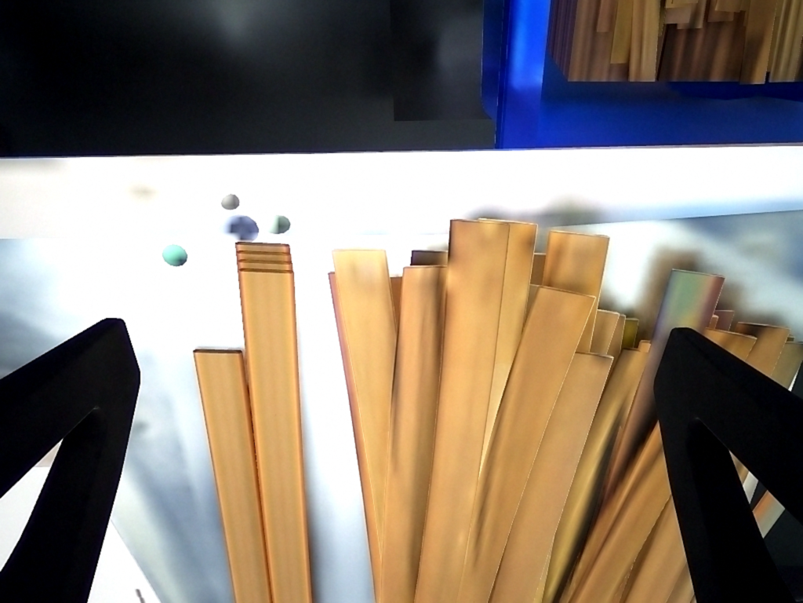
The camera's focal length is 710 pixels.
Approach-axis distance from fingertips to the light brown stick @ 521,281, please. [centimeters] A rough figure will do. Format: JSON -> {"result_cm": 9}
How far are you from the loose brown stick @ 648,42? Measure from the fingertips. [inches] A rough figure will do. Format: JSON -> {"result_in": 18}
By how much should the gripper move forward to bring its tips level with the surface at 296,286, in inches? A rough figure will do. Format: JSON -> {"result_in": 4}
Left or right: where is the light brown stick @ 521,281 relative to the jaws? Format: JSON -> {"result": "right"}
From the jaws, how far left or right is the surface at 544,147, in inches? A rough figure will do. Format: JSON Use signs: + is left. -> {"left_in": -4}
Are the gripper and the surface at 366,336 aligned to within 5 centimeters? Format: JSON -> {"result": false}
